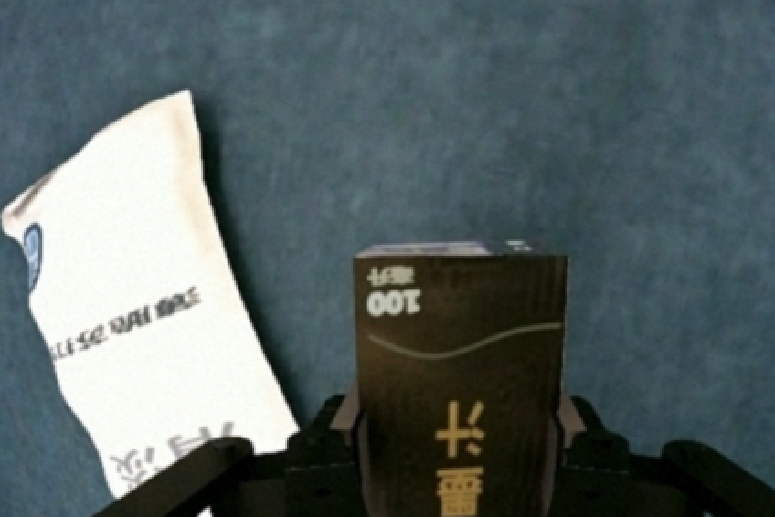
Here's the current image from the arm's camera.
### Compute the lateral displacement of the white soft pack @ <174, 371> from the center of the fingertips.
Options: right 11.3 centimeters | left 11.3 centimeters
left 11.3 centimeters

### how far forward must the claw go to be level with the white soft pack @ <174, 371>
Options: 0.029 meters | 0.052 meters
0.052 meters

